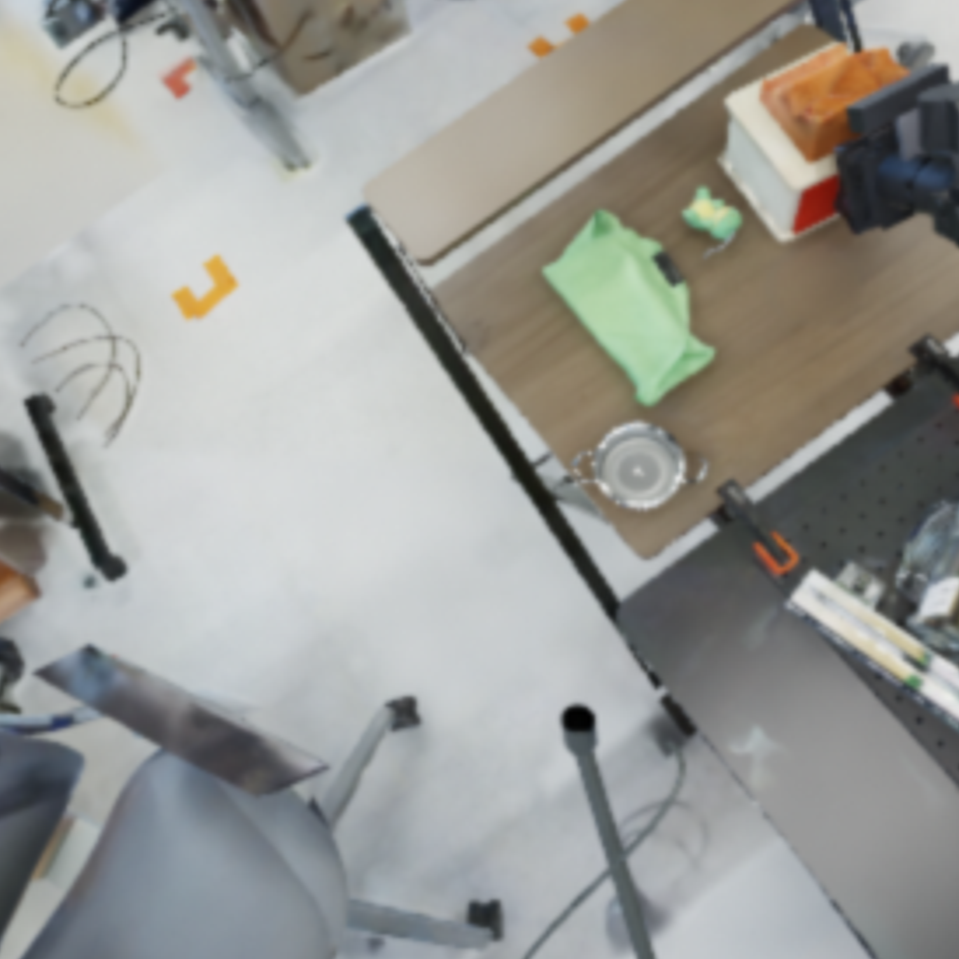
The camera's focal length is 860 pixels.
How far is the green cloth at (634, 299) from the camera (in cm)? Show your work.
Physical size ≈ 13.0 cm
Edges: (591, 332), (675, 270)
Size in the image = √((675 − 591)² + (332 − 270)²) = 104 px
Distance from the camera = focal length × physical size / size in the image = 860 × 13.0 / 104 = 107.5 cm
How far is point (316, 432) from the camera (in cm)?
189.3
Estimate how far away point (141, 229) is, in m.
2.215
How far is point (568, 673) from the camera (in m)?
1.597
